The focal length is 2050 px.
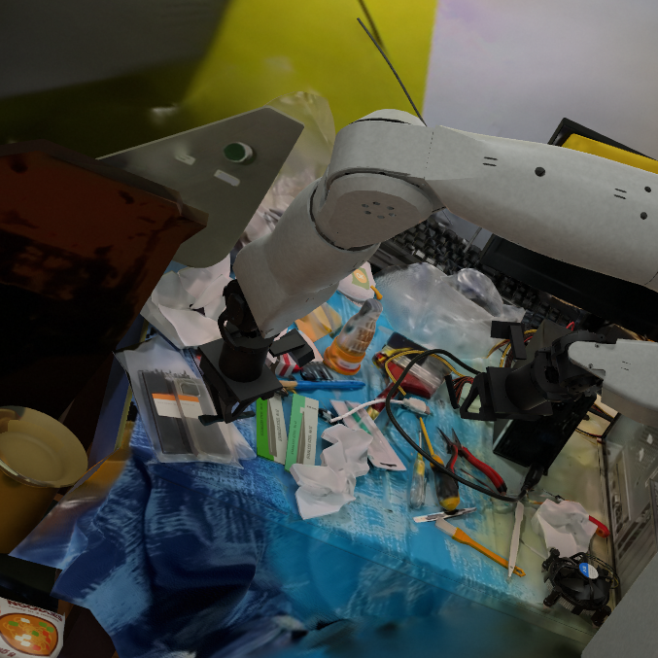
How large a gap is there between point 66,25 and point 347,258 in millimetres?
1257

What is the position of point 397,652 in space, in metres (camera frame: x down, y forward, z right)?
(0.445, 2.816, 0.094)

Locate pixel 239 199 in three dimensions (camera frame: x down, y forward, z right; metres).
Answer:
(-0.175, 2.789, -0.121)

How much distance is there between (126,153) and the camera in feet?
9.084

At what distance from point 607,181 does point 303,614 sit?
3.099 ft

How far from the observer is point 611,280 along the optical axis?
3.239 meters

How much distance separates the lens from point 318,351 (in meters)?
2.985

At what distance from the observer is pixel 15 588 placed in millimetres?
2756

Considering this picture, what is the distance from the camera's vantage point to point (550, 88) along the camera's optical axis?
10.946 ft

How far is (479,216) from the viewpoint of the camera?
208.2cm

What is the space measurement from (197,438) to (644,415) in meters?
0.587

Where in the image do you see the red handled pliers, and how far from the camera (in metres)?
[495, 479], 2.913 metres

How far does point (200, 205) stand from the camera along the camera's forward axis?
2796mm

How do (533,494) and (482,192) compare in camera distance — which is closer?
(482,192)

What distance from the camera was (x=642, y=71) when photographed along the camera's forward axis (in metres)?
3.308

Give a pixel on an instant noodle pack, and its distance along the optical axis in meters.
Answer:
[23, 650], 2.636 meters

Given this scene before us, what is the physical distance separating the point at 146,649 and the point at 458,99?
42.46 inches

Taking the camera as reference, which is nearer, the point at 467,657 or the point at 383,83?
the point at 467,657

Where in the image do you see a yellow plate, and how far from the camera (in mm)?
[40,449], 2787 mm

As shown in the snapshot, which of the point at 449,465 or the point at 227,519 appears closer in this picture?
the point at 227,519
